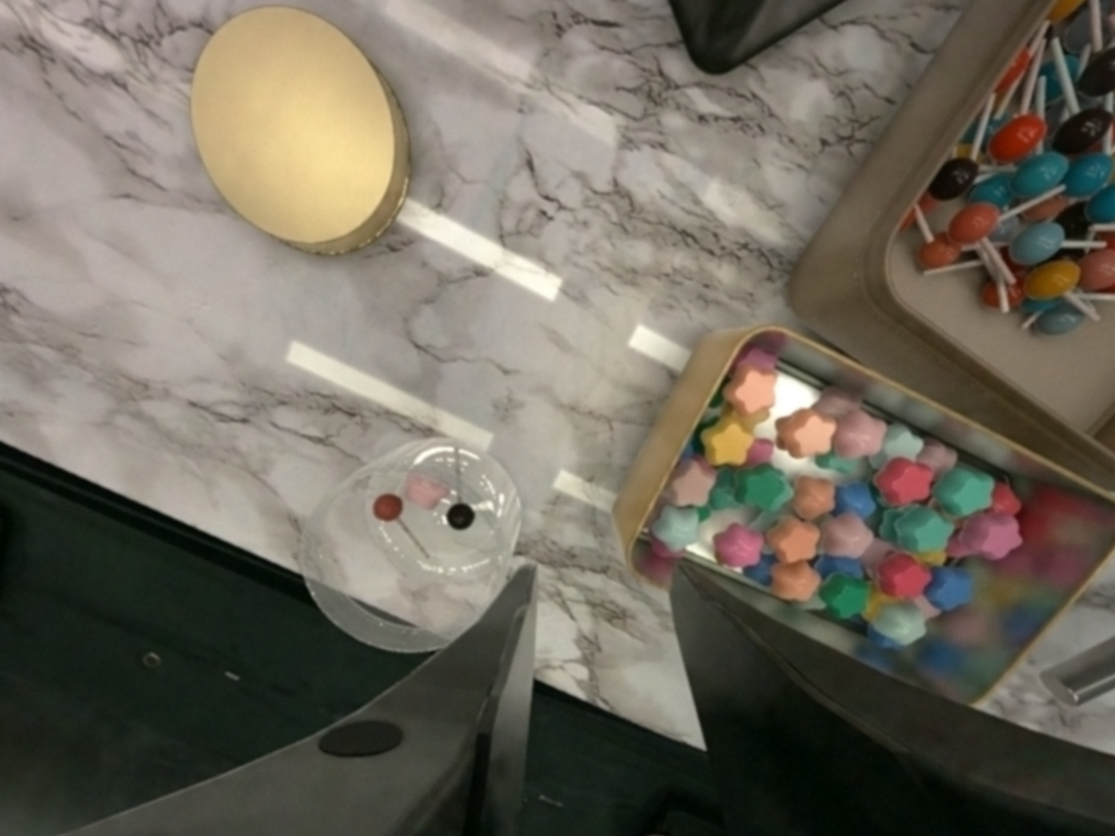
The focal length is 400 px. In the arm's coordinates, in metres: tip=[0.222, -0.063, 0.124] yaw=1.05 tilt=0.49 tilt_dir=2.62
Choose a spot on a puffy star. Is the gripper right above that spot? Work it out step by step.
Puffy star: pixel (899, 485)
Where the gripper would land: (586, 460)
Gap right in the picture: about 0.141 m
Gap up in the picture: about -0.004 m
Picture right, in the arm's axes = (cos(yaw), sin(yaw)) = (cos(1.05), sin(1.05)) = (0.498, 0.867)
Picture up, in the arm's axes = (-sin(yaw), cos(yaw)) = (-0.867, 0.498)
Move = gap right * picture right + gap up * picture up = 0.141 * (0.498, 0.867) + (-0.004) * (-0.867, 0.498) = (0.074, 0.120) m
Goal = tip + move = (0.222, -0.063) + (0.074, 0.120) = (0.296, 0.057) m
Length of the move = sqrt(0.074^2 + 0.120^2) = 0.141 m
Lined up (within 0.02 m)? 0.141 >= 0.02, so no
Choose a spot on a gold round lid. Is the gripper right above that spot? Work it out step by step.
Gold round lid: pixel (291, 131)
Where the gripper would land: (586, 460)
Gap right in the picture: about -0.121 m
Gap up in the picture: about 0.141 m
Picture right, in the arm's axes = (cos(yaw), sin(yaw)) = (cos(1.05), sin(1.05)) = (0.498, 0.867)
Picture up, in the arm's axes = (-sin(yaw), cos(yaw)) = (-0.867, 0.498)
Move = gap right * picture right + gap up * picture up = -0.121 * (0.498, 0.867) + 0.141 * (-0.867, 0.498) = (-0.183, -0.035) m
Goal = tip + move = (0.222, -0.063) + (-0.183, -0.035) = (0.039, -0.098) m
Length of the move = sqrt((-0.183)^2 + (-0.035)^2) = 0.186 m
Lined up (within 0.02 m)? 0.186 >= 0.02, so no
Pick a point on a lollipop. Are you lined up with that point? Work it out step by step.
Lollipop: pixel (1030, 178)
Where the gripper would land: (586, 460)
Gap right in the picture: about 0.169 m
Gap up in the picture: about 0.119 m
Picture right, in the arm's axes = (cos(yaw), sin(yaw)) = (cos(1.05), sin(1.05)) = (0.498, 0.867)
Picture up, in the arm's axes = (-sin(yaw), cos(yaw)) = (-0.867, 0.498)
Move = gap right * picture right + gap up * picture up = 0.169 * (0.498, 0.867) + 0.119 * (-0.867, 0.498) = (-0.019, 0.206) m
Goal = tip + move = (0.222, -0.063) + (-0.019, 0.206) = (0.203, 0.143) m
Length of the move = sqrt((-0.019)^2 + 0.206^2) = 0.207 m
Lined up (within 0.02 m)? 0.207 >= 0.02, so no
